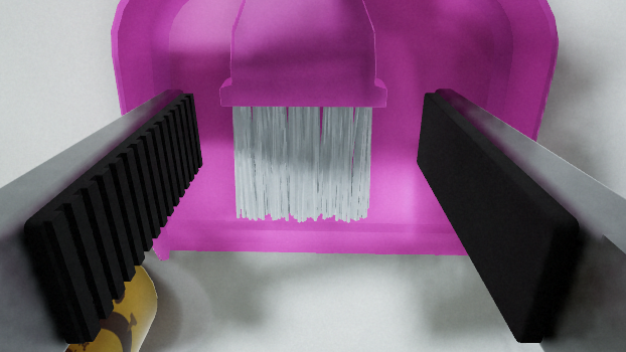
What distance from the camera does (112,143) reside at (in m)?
0.069

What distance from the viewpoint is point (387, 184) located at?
0.152m

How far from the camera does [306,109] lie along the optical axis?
12.7 centimetres

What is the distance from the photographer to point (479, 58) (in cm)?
13.1

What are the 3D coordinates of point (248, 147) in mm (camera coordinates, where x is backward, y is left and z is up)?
(-133, 22, 10)

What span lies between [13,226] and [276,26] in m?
0.086

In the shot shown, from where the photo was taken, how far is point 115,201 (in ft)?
0.207

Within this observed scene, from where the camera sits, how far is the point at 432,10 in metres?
0.125

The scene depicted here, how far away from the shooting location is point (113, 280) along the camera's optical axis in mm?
62

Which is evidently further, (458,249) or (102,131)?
(458,249)

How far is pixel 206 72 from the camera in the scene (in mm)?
134

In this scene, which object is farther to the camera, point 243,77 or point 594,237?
point 243,77

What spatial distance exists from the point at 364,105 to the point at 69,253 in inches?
3.65

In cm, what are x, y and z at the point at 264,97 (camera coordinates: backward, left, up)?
(-12.3, 1.5, 2.4)

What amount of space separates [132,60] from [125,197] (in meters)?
0.068

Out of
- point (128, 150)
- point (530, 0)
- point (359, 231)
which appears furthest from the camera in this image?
point (359, 231)

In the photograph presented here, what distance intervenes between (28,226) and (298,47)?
8.6 cm

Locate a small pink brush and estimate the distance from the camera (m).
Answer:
(276,69), 0.119 m
